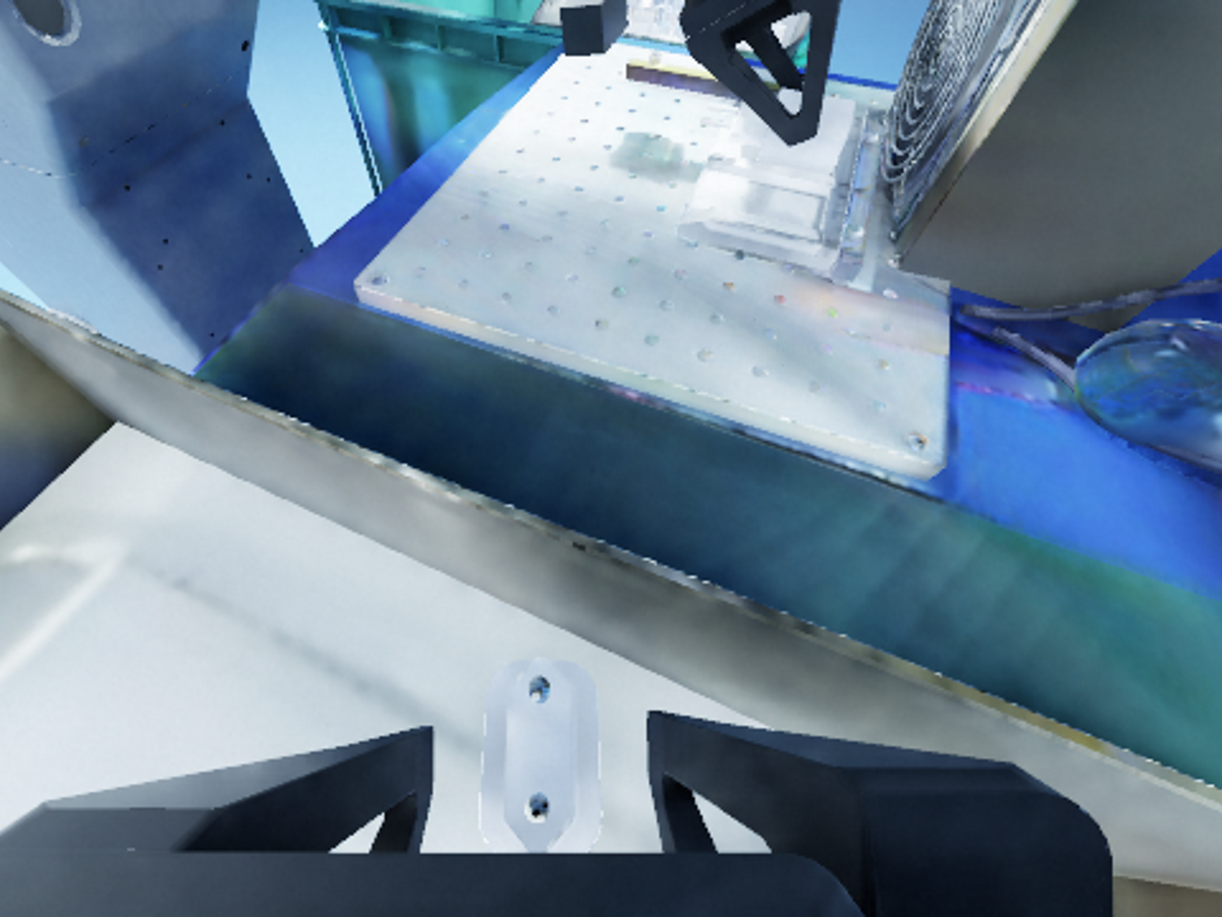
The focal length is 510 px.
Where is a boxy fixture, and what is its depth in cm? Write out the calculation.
Position in the image: (777, 194)
Edges: (705, 161), (850, 195)
Size in the image = √((850 − 705)² + (195 − 161)²) = 149 px
Physical size ≈ 8.1 cm
Distance from the camera = focal length × physical size ÷ size in the image = 510 × 8.1 ÷ 149 = 27.7 cm
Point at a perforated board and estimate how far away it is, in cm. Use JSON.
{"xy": [614, 138], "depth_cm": 33.2}
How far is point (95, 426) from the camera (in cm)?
21.3
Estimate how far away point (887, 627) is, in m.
0.179
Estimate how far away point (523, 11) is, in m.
0.837
